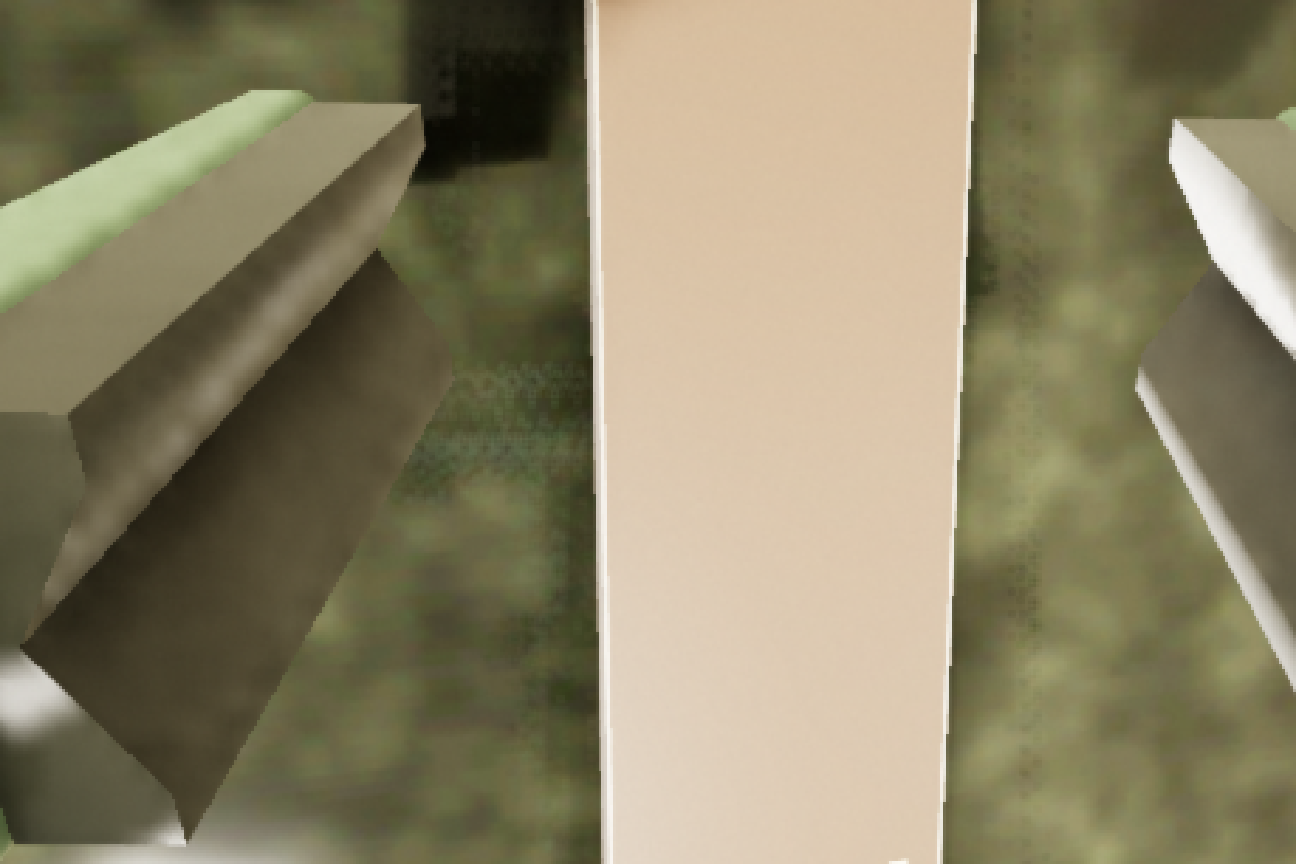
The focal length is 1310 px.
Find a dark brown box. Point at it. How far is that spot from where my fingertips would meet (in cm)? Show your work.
Where the fingertips would meet: at (798, 235), depth: about 10.1 cm
Dark brown box: at (769, 724), depth: about 11.7 cm
Forward = object depth - fingertip depth = 11.7 - 10.1 = 1.6 cm
Right of the fingertips: about -0.3 cm
Down from the fingertips: about 4.1 cm
Distance = sqrt(forward^2 + right^2 + down^2) = sqrt(1.6^2 + (-0.3)^2 + 4.1^2) = 4.4 cm
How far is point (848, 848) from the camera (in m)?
0.12
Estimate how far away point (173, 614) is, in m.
0.06
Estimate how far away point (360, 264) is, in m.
0.09
